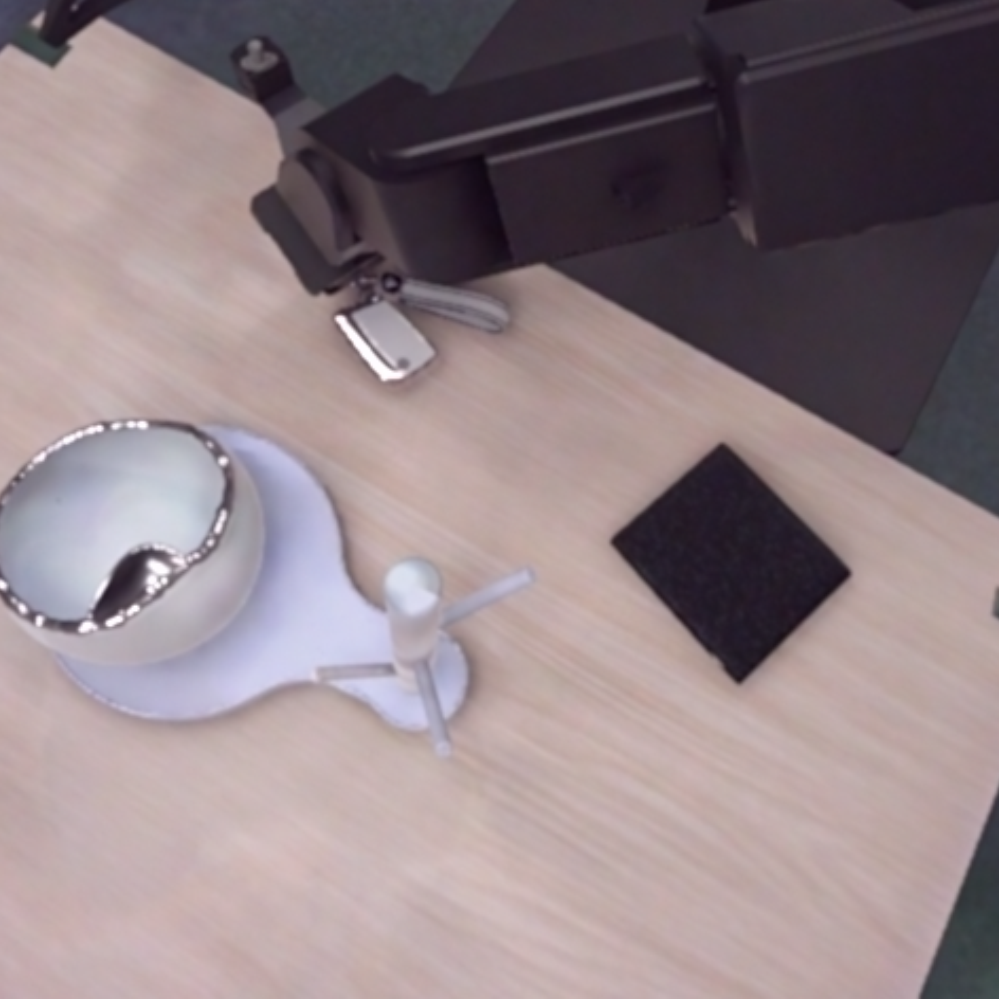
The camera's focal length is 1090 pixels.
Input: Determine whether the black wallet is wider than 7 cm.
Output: Yes.
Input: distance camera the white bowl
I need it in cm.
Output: 61.7 cm.
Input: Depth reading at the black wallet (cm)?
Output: 65.8 cm.
